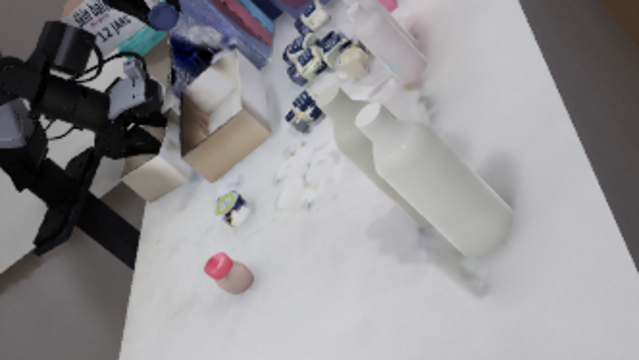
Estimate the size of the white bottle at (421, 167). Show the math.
True size ≈ 17.4 cm
Opposite edges: (362, 108), (498, 244)
Apparent size = √((498 − 362)² + (244 − 108)²) = 192 px
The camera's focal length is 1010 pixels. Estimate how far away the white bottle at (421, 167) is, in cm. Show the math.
Depth = focal length × true size ÷ apparent size = 1010 × 17.4 ÷ 192 = 91.5 cm
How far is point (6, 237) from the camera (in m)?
2.035
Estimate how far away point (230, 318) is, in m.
1.114
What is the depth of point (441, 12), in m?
1.231
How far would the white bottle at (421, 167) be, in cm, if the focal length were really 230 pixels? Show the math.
Depth = focal length × true size ÷ apparent size = 230 × 17.4 ÷ 192 = 20.8 cm
